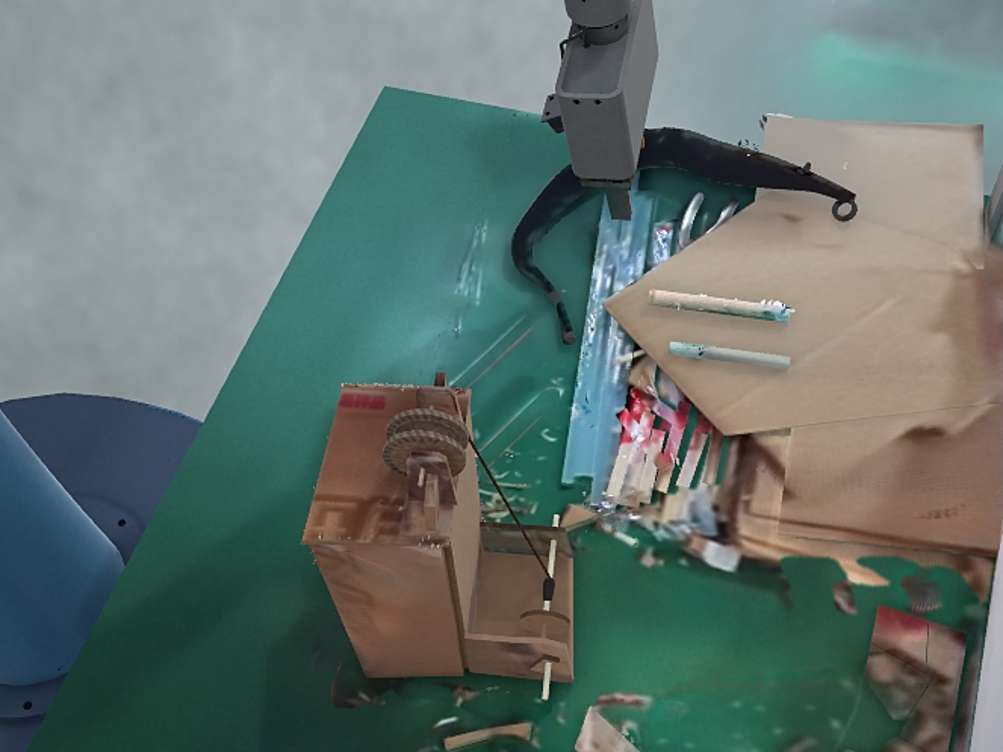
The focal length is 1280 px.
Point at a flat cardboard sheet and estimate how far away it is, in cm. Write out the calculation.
Pixel: (857, 301)
Edge pixels: (621, 328), (989, 285)
Apparent size = √((989 - 621)² + (328 - 285)²) = 371 px
Actual size ≈ 31.0 cm
Distance from the camera = focal length × actual size / apparent size = 1280 × 31.0 / 371 = 107.0 cm
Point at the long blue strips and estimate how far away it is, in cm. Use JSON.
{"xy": [627, 239], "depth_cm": 111.6}
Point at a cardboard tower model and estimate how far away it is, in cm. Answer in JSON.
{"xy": [433, 566], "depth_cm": 74.5}
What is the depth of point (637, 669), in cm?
90.0
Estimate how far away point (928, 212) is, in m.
1.12
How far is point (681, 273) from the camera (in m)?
1.09
